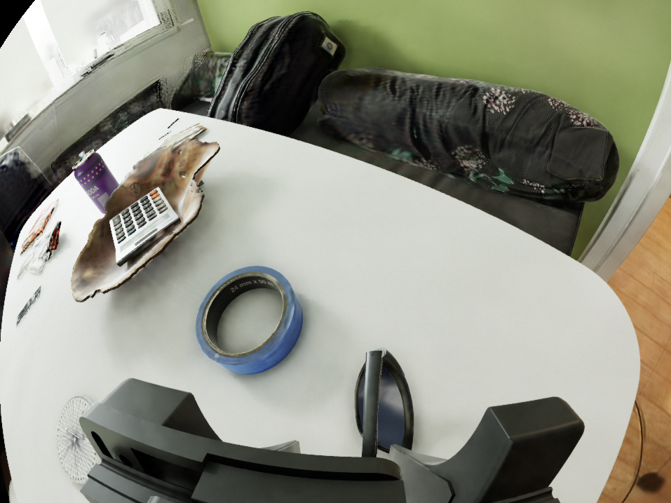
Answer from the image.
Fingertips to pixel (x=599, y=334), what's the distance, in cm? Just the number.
23.9

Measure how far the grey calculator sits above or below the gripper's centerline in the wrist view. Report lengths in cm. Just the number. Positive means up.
+10.5

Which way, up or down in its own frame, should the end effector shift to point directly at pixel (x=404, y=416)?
down

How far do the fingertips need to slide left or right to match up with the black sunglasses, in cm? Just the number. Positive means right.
+2.5

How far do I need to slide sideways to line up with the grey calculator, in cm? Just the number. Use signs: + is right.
-25.5

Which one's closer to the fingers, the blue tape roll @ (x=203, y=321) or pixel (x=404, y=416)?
pixel (x=404, y=416)

